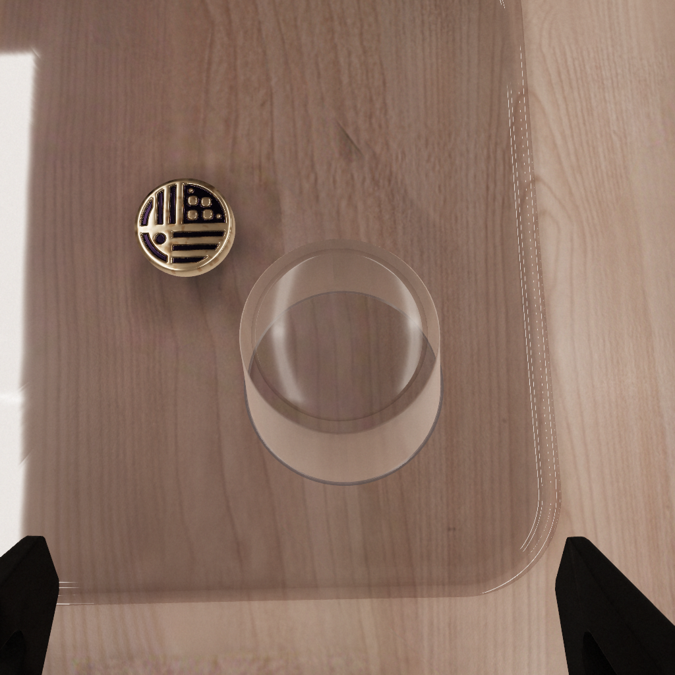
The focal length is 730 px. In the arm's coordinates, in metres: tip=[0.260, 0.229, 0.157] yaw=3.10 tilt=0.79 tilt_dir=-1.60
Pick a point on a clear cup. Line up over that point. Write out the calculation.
Clear cup: pixel (311, 399)
Spot straight below the gripper: (328, 519)
Offset right in the picture ≈ -0.001 m
Offset up in the picture ≈ 0.032 m
Picture right, in the arm's axes = (cos(yaw), sin(yaw)) = (cos(3.10), sin(3.10)) = (-0.999, 0.042)
Picture up, in the arm's axes = (-sin(yaw), cos(yaw)) = (-0.042, -0.999)
Move = offset right × picture right + offset up × picture up = -0.001 × (-0.999, 0.042) + 0.032 × (-0.042, -0.999) = (0.000, -0.032) m
Goal = tip + move = (0.260, 0.229) + (0.000, -0.032) = (0.260, 0.197) m
Length of the move = √(0.000² + (-0.032)²) = 0.032 m
Lined up before moving (within 0.02 m)? 0.032 ≥ 0.02, so no
